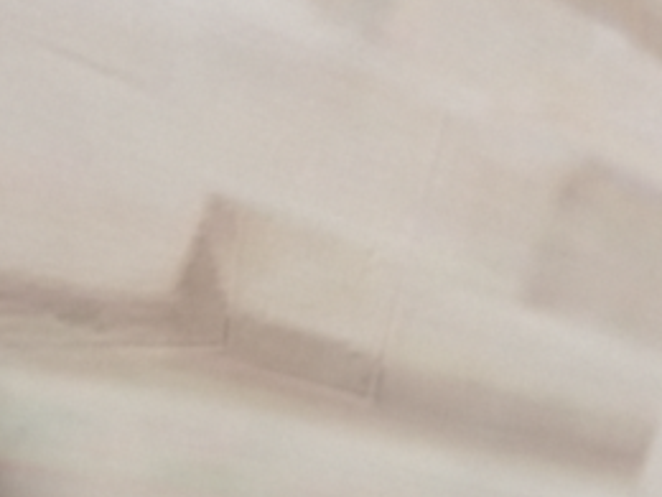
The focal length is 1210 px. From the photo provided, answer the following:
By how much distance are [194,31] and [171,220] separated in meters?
0.04

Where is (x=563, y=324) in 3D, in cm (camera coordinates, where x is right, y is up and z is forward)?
(6.3, -2.1, 33.2)

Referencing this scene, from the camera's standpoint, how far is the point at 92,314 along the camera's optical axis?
242 millimetres

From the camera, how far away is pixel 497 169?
301 millimetres

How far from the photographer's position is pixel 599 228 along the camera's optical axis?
1.083ft

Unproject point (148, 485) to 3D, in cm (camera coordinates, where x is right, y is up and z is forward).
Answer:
(-4.0, -5.1, 26.1)

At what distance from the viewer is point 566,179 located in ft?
1.04

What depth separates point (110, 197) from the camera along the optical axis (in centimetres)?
23.7

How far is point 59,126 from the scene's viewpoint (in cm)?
22.7

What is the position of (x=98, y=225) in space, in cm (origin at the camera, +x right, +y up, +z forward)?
(-4.6, 0.5, 23.7)

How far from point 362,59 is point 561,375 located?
118mm

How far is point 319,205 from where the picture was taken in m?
0.27

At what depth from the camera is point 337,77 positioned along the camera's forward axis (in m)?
0.26

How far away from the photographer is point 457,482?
0.32 metres
